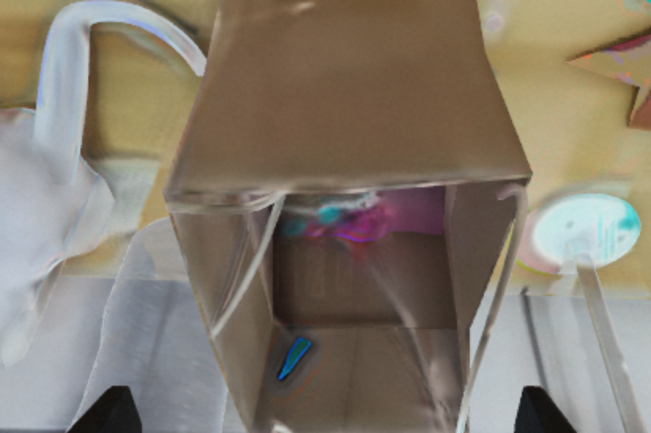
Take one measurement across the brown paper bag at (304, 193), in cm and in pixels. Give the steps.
Real size ~ 8.3 cm
Endpoints: (162, 188), (527, 202)
Size in the image = sqrt((527 - 162)**2 + (202 - 188)**2) = 365 px
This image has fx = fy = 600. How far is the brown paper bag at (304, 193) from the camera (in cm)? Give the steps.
Depth = focal length * real size / size in the image = 600 * 8.3 / 365 = 13.6 cm
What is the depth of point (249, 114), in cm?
15.2
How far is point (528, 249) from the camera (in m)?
0.311
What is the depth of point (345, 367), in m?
0.250
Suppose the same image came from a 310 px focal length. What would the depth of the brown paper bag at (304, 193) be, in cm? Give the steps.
Depth = focal length * real size / size in the image = 310 * 8.3 / 365 = 7.0 cm
